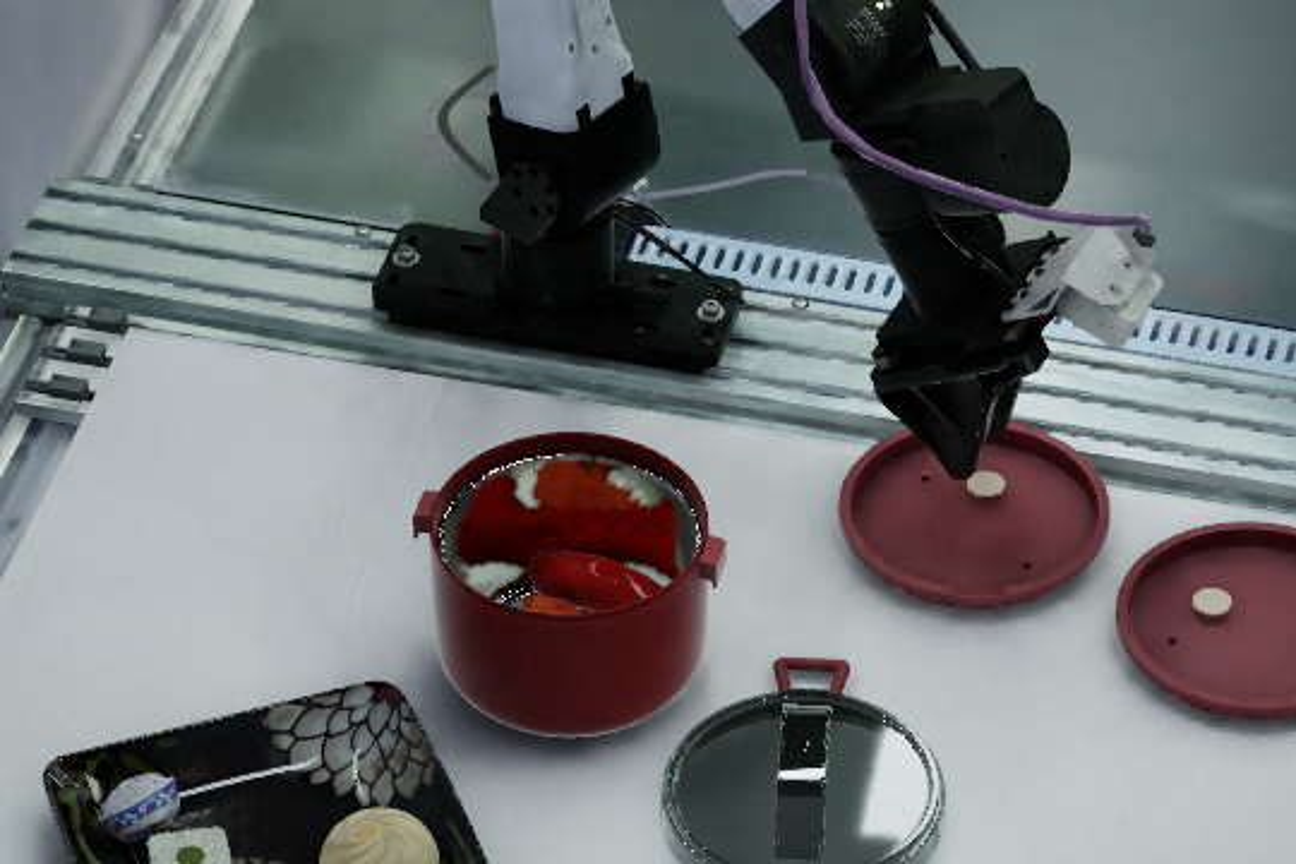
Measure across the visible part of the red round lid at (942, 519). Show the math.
Real size: about 14.7 cm
Edge pixels: (840, 526), (1111, 508)
Size in pixels = sqrt((1111 - 840)^2 + (526 - 508)^2) = 272 px
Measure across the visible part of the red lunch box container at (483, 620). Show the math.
Real size: about 16.7 cm
Edge pixels: (547, 432), (610, 731)
Size in pixels = sqrt((610 - 547)^2 + (731 - 432)^2) = 306 px
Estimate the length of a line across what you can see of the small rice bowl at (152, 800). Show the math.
Real size: about 3.5 cm
Edge pixels: (106, 802), (174, 813)
Size in pixels = sqrt((174 - 106)^2 + (813 - 802)^2) = 69 px
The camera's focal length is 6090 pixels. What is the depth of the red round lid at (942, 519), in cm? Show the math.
Distance = focal length * real size / size in pixels = 6090 * 14.7 / 272 = 329.1 cm
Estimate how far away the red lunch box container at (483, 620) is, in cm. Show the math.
Distance = focal length * real size / size in pixels = 6090 * 16.7 / 306 = 332.4 cm
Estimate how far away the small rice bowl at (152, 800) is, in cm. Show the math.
Distance = focal length * real size / size in pixels = 6090 * 3.5 / 69 = 308.9 cm
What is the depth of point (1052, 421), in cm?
335.5
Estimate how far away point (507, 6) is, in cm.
327.1
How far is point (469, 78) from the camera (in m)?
3.584
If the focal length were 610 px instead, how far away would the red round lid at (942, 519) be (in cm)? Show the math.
Distance = focal length * real size / size in pixels = 610 * 14.7 / 272 = 33.0 cm
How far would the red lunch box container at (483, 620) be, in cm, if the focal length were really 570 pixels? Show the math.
Distance = focal length * real size / size in pixels = 570 * 16.7 / 306 = 31.1 cm
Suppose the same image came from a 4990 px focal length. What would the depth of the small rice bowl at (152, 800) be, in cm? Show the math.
Distance = focal length * real size / size in pixels = 4990 * 3.5 / 69 = 253.1 cm
